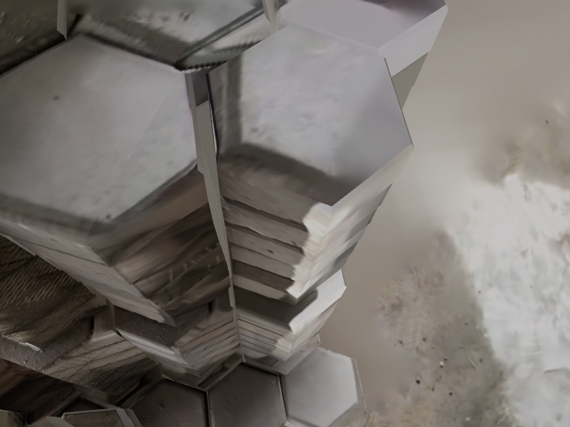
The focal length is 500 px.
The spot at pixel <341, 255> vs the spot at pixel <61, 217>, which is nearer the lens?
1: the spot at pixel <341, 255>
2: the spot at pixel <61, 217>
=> 2
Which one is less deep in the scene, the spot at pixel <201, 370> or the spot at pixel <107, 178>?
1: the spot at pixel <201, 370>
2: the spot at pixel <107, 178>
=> 2
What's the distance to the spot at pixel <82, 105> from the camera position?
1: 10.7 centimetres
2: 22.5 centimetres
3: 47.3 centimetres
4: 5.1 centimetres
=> 3
